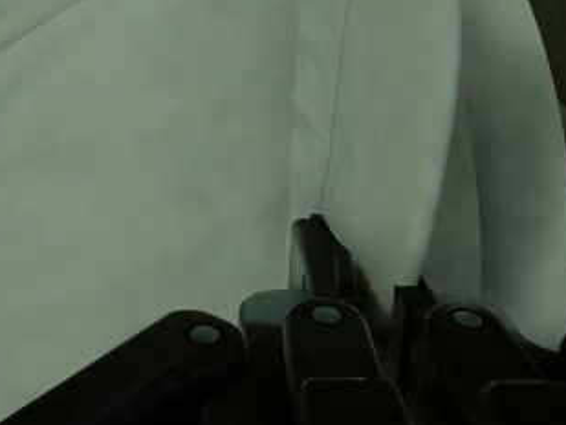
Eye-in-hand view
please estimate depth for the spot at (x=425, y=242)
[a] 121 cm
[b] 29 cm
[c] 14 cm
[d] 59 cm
c
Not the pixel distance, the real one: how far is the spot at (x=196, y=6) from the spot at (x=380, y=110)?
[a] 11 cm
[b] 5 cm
a
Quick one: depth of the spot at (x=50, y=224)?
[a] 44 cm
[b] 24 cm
b
